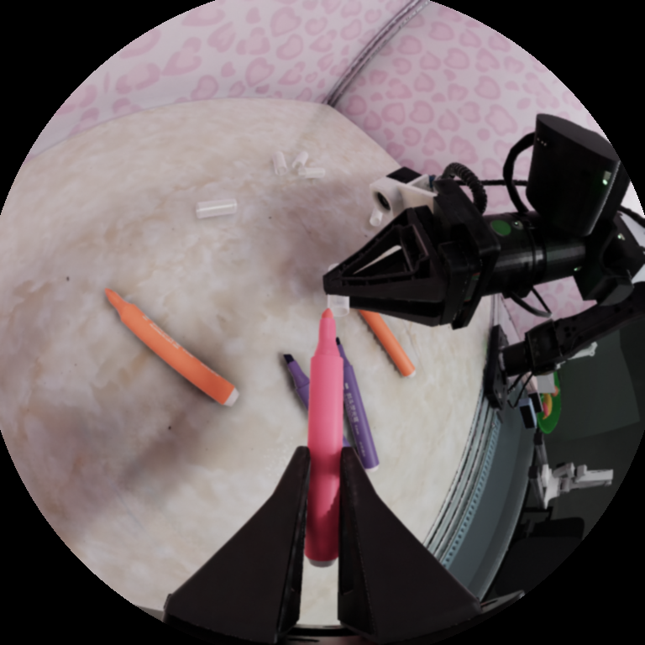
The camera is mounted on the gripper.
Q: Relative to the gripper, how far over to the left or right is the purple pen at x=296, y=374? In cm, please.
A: 2.1 centimetres to the left.
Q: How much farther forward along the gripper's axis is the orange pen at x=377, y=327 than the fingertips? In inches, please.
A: About 5.8 inches.
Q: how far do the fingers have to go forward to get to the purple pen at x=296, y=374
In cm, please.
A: About 8.1 centimetres.
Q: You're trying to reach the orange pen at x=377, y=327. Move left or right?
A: Right.
